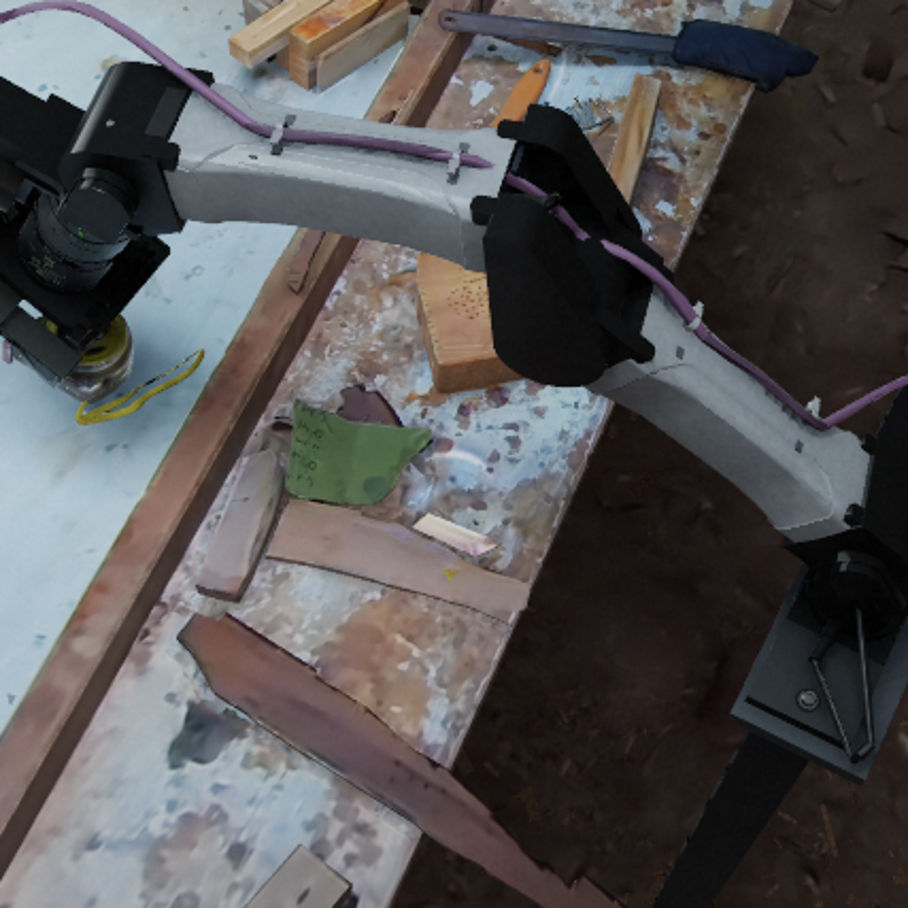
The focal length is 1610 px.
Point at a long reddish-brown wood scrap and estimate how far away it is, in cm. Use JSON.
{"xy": [290, 711], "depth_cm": 106.4}
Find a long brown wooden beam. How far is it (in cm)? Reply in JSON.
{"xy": [3, 783], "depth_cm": 99.3}
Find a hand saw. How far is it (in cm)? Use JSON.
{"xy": [749, 60], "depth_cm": 133.9}
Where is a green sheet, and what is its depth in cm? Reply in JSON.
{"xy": [330, 443], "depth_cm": 115.5}
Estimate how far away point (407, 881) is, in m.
1.797
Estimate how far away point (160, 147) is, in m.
0.840
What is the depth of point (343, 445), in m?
1.160
